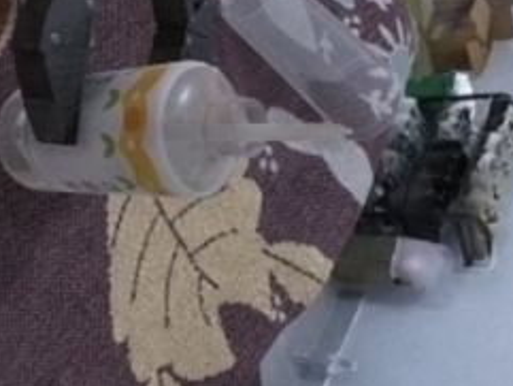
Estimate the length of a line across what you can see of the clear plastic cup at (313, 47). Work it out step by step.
True size ≈ 6.7 cm
Endpoints: (283, 78), (340, 22)
Size in pixels = √((340 − 283)² + (78 − 22)²) = 80 px
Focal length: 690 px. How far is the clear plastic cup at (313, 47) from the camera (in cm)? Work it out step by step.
Distance = focal length × true size / size in pixels = 690 × 6.7 / 80 = 57.8 cm
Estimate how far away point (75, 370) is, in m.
0.414
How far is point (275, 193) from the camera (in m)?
0.597
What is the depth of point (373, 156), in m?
0.685
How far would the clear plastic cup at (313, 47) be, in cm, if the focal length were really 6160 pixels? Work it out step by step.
Distance = focal length × true size / size in pixels = 6160 × 6.7 / 80 = 515.9 cm
